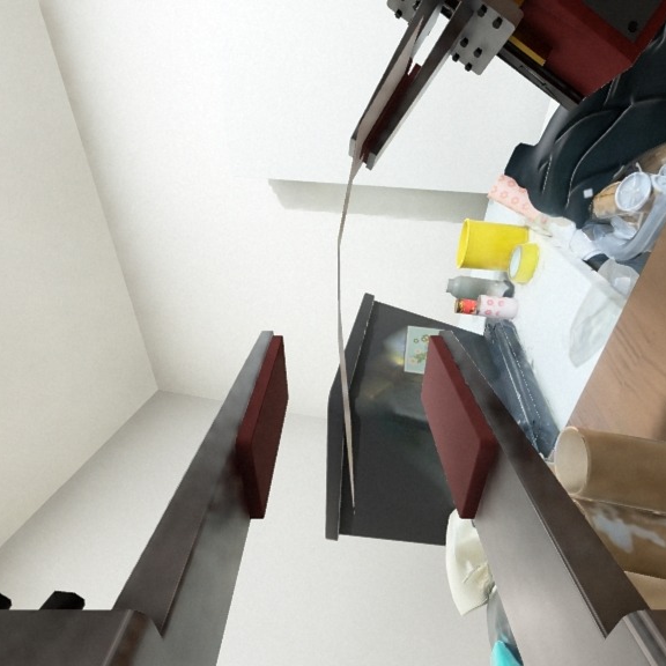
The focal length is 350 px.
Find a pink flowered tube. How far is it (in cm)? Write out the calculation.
Pixel: (497, 305)
Edge pixels: (476, 305), (517, 309)
Apparent size = sqrt((517 - 476)^2 + (309 - 305)^2) = 41 px
Real size: about 11.2 cm
Depth = focal length * real size / apparent size = 350 * 11.2 / 41 = 95.6 cm
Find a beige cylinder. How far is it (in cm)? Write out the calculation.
Pixel: (651, 485)
Edge pixels: (630, 507), (643, 438)
Apparent size = sqrt((643 - 630)^2 + (507 - 438)^2) = 70 px
Real size: about 6.0 cm
Depth = focal length * real size / apparent size = 350 * 6.0 / 70 = 30.0 cm
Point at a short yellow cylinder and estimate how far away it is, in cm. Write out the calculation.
Pixel: (519, 259)
Edge pixels: (518, 283), (528, 243)
Apparent size = sqrt((528 - 518)^2 + (283 - 243)^2) = 41 px
Real size: about 10.2 cm
Depth = focal length * real size / apparent size = 350 * 10.2 / 41 = 87.1 cm
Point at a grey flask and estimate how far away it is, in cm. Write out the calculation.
Pixel: (476, 288)
Edge pixels: (445, 285), (513, 292)
Apparent size = sqrt((513 - 445)^2 + (292 - 285)^2) = 68 px
Real size: about 19.0 cm
Depth = focal length * real size / apparent size = 350 * 19.0 / 68 = 97.8 cm
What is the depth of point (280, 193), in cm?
178.3
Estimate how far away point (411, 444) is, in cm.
65.3
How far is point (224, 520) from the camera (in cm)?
5.8
